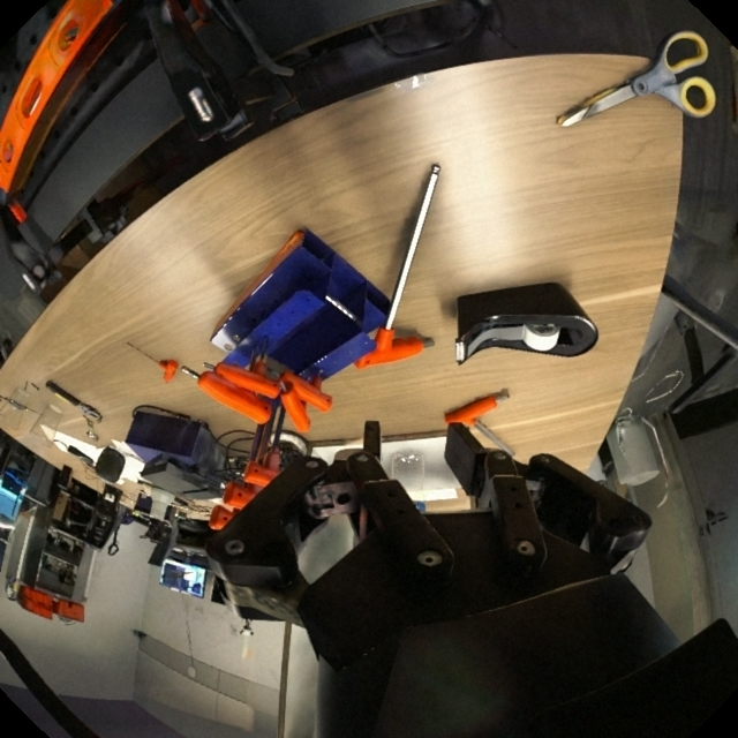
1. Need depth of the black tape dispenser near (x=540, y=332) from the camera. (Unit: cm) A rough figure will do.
approximately 32 cm
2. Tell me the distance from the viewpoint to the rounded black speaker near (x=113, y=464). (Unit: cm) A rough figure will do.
approximately 80 cm
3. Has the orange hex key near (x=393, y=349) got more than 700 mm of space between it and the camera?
no
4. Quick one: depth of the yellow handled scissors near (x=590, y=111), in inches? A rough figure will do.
approximately 7 in
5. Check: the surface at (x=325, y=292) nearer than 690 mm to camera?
yes
